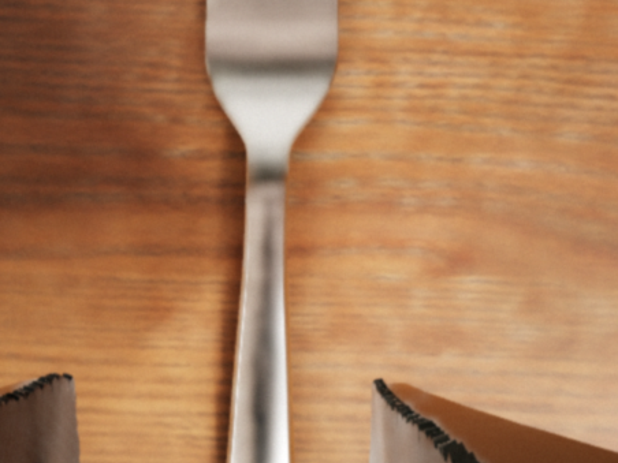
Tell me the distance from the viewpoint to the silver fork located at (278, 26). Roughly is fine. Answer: Estimated at 15 cm.
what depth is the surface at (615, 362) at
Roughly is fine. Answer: I'd say 15 cm.
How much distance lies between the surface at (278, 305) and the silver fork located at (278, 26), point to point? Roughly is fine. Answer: About 5 cm apart.
